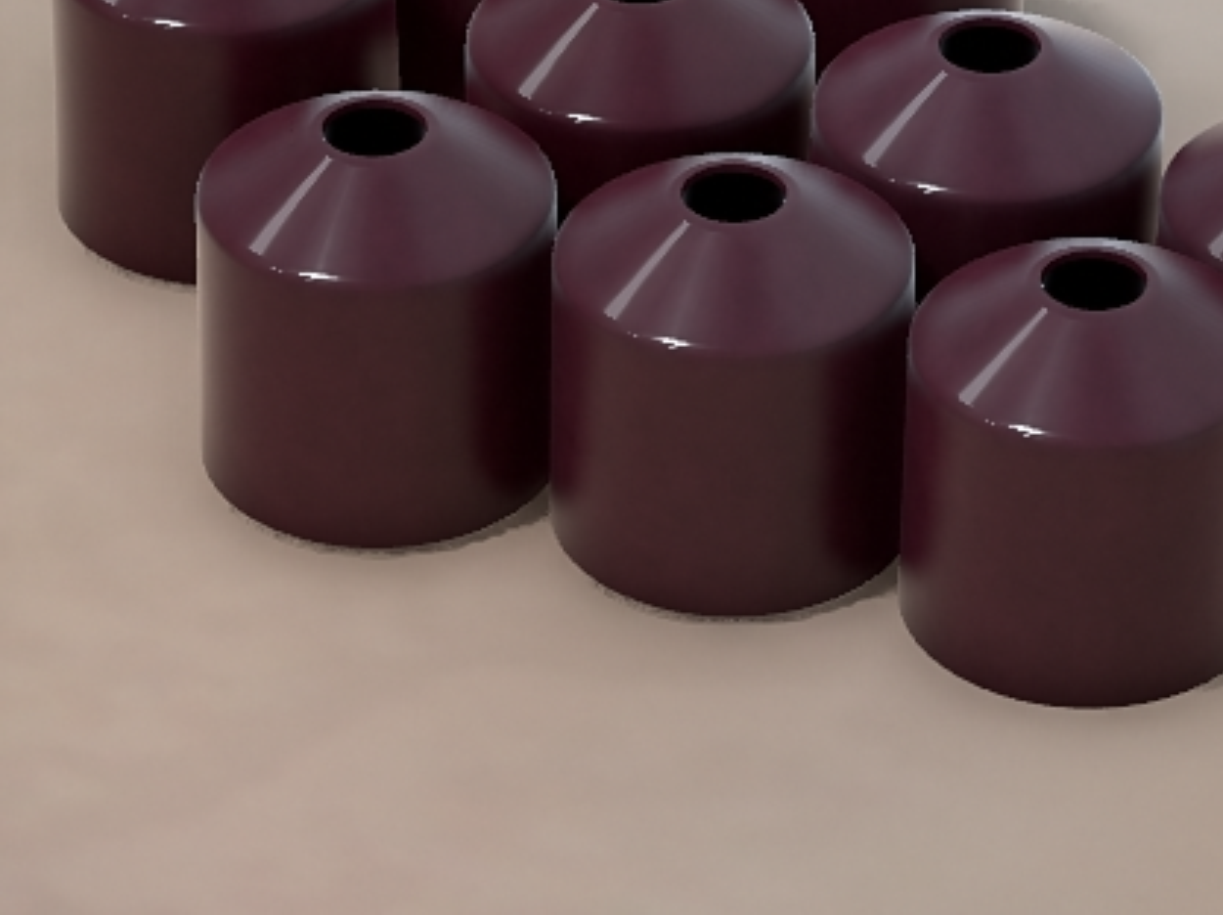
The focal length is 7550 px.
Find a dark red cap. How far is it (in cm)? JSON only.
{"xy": [373, 271], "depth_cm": 60.8}
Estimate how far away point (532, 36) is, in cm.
63.4
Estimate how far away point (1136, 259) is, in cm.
60.5
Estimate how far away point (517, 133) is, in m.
0.625
